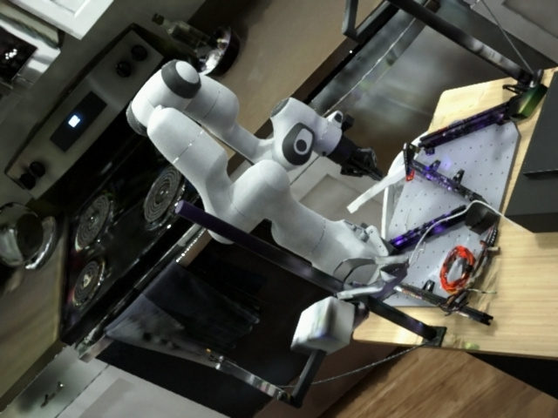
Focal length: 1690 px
estimated depth of the dark towel at 214,315 (centimetres)	506
closest between the white box at 316,333 and pixel 124,90	white box at 316,333
Euclidean distance the dark towel at 214,315 to the white box at 316,333 (centimetres)	146
